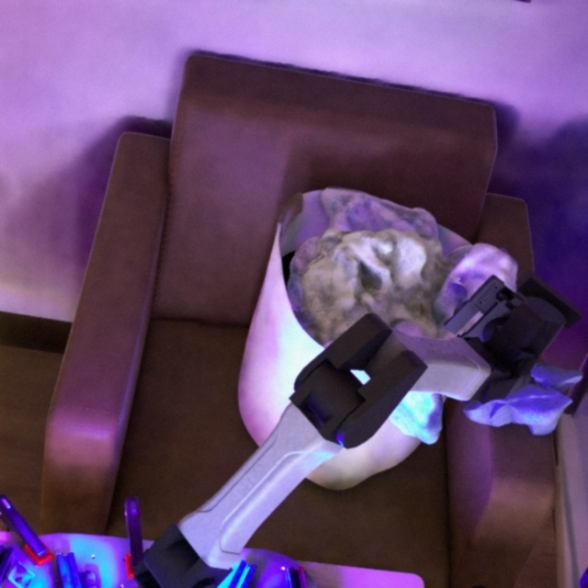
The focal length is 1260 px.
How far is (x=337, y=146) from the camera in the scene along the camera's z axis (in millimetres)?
2187

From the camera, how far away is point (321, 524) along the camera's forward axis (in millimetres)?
2055

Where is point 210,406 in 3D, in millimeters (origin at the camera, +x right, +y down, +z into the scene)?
(-144, 195, 2186)

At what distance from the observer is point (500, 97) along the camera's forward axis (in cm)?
228.6

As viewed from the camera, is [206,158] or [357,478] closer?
[357,478]

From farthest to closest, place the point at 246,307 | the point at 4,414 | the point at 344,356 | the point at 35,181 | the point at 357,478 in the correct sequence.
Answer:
the point at 4,414
the point at 35,181
the point at 246,307
the point at 357,478
the point at 344,356

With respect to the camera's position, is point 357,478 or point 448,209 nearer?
point 357,478

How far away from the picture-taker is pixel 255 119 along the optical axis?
85.37 inches

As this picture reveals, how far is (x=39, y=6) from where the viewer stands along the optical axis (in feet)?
7.236

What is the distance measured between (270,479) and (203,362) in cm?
89.8

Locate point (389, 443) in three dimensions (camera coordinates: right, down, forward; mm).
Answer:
(153, 239, 2026)

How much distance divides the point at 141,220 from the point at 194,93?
23.7cm

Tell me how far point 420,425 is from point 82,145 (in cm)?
95.1

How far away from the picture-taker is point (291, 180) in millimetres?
2206

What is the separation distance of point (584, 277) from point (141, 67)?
0.993m

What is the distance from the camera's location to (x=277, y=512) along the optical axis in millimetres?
2057

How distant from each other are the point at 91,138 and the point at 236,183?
1.176 ft

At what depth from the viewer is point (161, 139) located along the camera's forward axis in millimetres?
2307

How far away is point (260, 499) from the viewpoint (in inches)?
54.38

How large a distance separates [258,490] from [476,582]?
76.5 cm

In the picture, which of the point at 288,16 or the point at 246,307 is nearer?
the point at 288,16

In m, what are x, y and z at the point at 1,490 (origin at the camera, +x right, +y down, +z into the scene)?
(-0.590, 0.395, 2.546)

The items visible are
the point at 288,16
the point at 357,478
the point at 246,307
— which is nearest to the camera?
the point at 357,478
